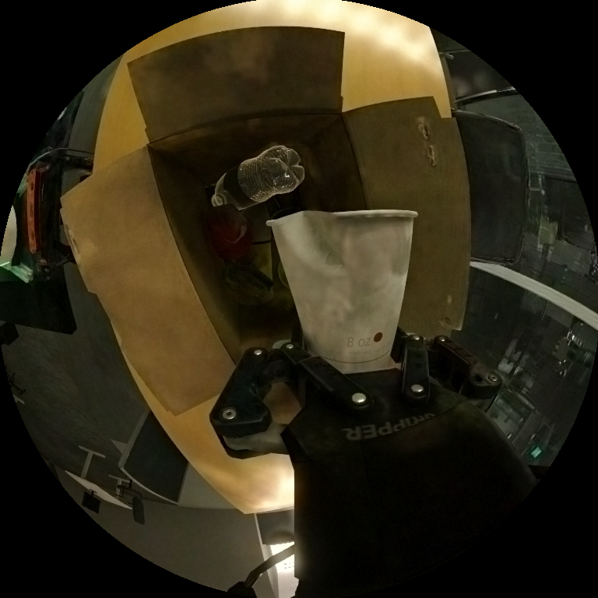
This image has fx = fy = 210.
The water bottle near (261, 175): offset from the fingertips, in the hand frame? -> 77 mm left, 144 mm up, 80 mm forward
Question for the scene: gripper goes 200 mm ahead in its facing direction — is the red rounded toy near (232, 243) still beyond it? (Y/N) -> N
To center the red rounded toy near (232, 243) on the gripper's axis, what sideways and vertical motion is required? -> 119 mm left, 66 mm up
